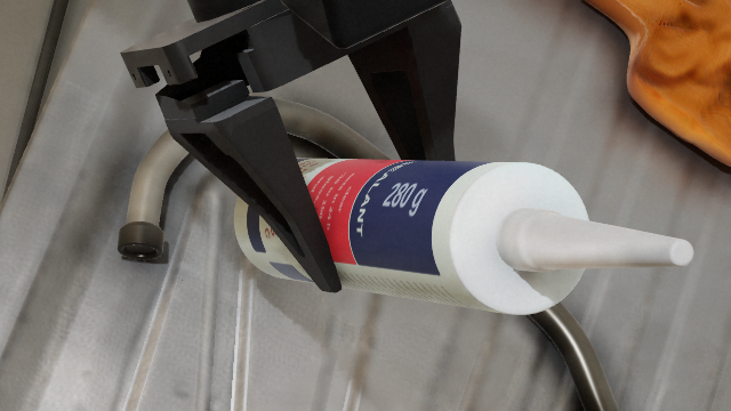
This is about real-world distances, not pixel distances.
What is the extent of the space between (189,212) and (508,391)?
144 millimetres

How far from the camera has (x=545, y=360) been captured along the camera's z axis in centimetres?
106.3

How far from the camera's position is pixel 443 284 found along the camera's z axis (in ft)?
2.66

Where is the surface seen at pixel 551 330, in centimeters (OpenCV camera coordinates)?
(7.3, 4.9, 105.5)

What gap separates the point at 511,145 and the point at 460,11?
0.06m

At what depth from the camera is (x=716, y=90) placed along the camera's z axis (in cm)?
109.0

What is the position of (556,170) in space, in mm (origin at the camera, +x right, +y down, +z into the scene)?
(78, -14, 1091)

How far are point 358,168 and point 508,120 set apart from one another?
0.20 meters

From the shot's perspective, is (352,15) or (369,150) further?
(369,150)

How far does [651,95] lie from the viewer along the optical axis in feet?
3.57

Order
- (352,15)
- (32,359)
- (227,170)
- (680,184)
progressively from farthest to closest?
(680,184) → (32,359) → (227,170) → (352,15)

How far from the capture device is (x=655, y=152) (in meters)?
1.10

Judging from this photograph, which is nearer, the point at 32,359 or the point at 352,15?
the point at 352,15

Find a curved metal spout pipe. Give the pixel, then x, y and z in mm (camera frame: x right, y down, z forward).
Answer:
(151, 178), at (-83, -10, 1041)

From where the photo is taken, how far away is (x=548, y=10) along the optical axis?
111.7cm

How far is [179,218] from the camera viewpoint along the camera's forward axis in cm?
105.5

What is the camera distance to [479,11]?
1.11 meters

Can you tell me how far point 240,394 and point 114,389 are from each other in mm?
48
